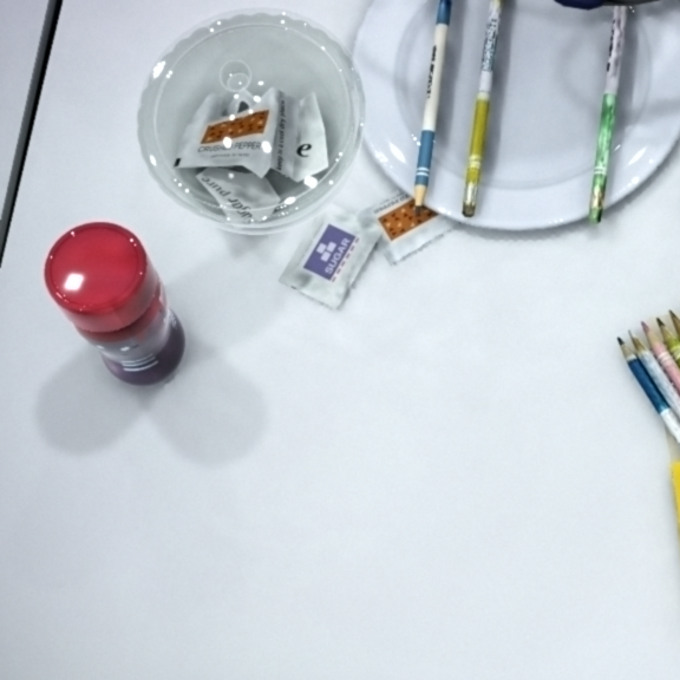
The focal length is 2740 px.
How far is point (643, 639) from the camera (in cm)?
139.5
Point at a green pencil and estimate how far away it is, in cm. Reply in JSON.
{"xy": [595, 214], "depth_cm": 146.2}
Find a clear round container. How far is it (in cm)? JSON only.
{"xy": [294, 92], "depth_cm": 143.4}
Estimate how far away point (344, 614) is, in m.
1.417
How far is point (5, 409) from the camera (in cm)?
147.8
